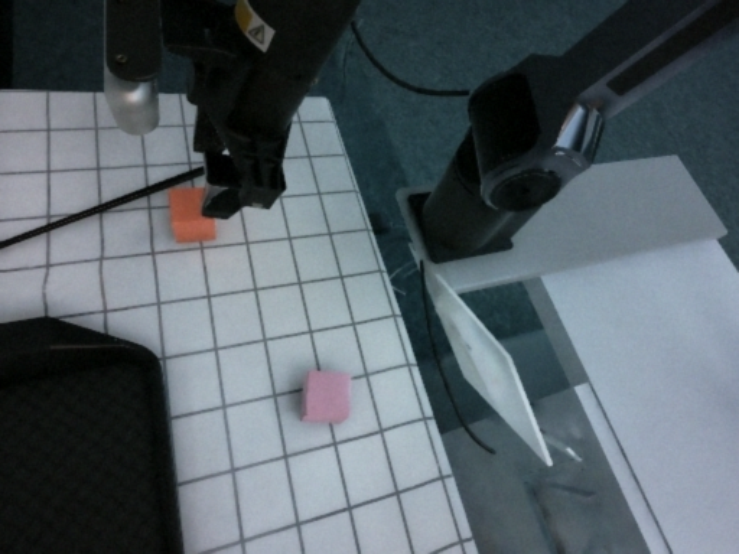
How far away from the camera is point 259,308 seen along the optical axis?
40.3cm

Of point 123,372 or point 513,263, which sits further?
point 513,263

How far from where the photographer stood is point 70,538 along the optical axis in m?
0.30

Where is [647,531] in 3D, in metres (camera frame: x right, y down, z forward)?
(0.246, 0.226, 0.408)

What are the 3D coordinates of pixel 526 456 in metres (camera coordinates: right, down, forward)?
(0.186, 0.214, 0.548)

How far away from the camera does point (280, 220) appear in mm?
447

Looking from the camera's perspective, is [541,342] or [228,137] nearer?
[228,137]

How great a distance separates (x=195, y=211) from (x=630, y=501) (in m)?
0.46

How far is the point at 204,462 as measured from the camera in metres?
0.34

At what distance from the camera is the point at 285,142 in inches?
12.03

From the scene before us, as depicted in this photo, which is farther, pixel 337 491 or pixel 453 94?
pixel 453 94

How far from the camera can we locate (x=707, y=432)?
18.23 inches

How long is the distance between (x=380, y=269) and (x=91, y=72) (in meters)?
1.37

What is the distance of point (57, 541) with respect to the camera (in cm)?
29.9

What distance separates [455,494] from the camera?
0.37 meters

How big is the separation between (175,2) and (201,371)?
10.09 inches

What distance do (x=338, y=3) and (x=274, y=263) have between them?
0.24 m

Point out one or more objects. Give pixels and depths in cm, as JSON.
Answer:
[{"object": "pink cube", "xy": [322, 397], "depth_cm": 35.0}]
